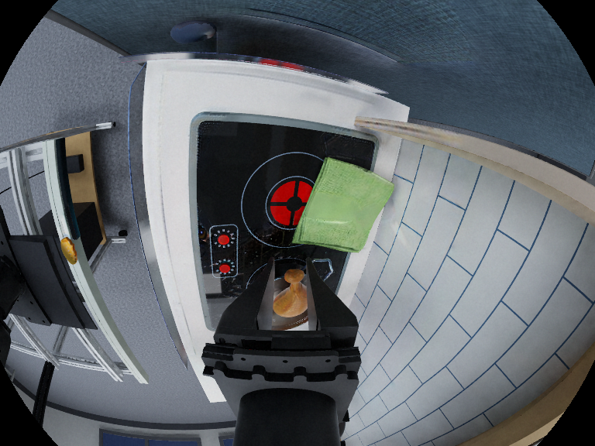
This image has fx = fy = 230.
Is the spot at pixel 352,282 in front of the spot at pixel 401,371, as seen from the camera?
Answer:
Nope
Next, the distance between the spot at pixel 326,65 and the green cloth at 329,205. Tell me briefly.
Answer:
That's roughly 33.0 cm.
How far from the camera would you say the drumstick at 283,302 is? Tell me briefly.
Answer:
I'd say 24.9 cm.
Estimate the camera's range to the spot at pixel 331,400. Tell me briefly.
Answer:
9.5 cm.
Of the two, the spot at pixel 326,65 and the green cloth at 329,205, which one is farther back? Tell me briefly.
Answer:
The spot at pixel 326,65 is deeper.
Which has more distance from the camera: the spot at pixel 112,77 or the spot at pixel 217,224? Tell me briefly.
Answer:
The more distant is the spot at pixel 112,77.
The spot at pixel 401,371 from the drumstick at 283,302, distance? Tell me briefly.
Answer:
Somewhere around 18.8 cm.
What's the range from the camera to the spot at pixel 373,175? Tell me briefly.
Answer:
23.9 cm, roughly.
